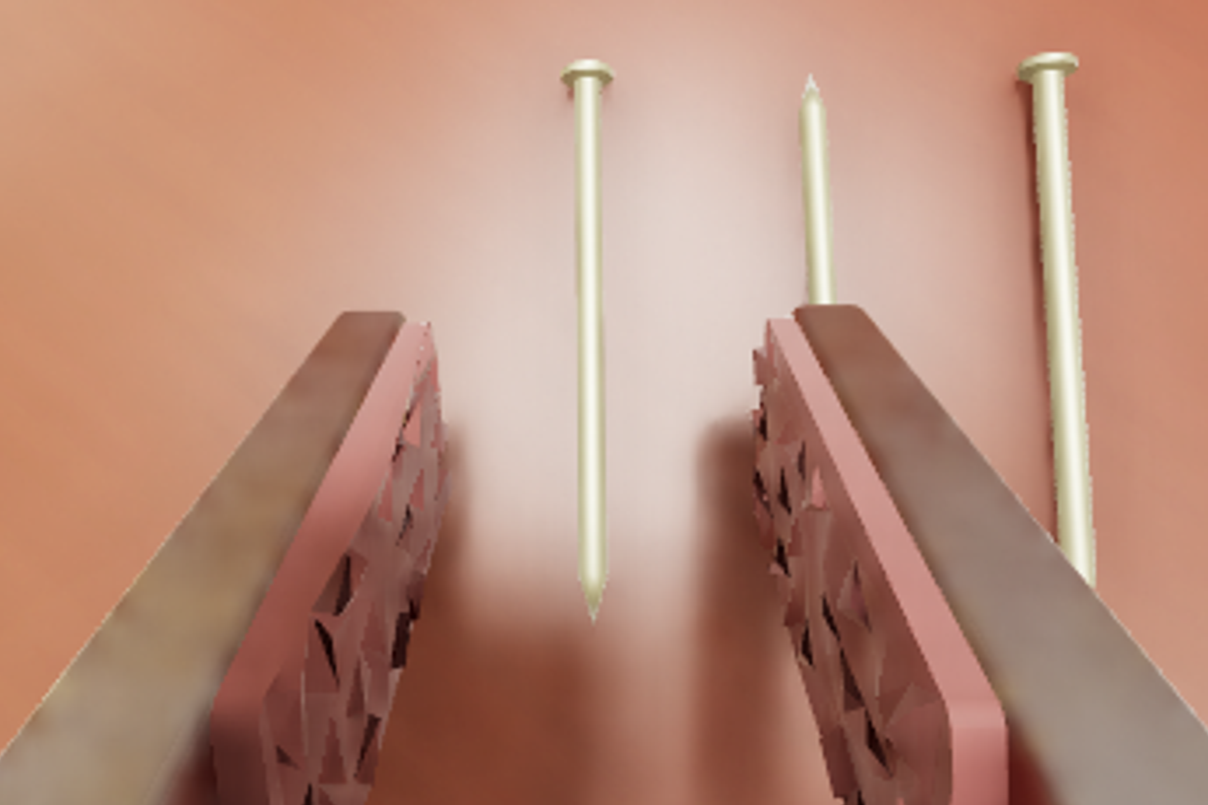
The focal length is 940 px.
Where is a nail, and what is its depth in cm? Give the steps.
Position in the image: (593, 551)
Edge pixels: (586, 60), (586, 598)
Span in the image = 598 - 60 = 538 px
Physical span ≈ 5.8 cm
Depth = focal length * physical span / span in the image = 940 * 5.8 / 538 = 10.1 cm
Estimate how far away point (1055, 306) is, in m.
0.098
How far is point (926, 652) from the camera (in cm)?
3.7
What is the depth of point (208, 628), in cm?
3.9
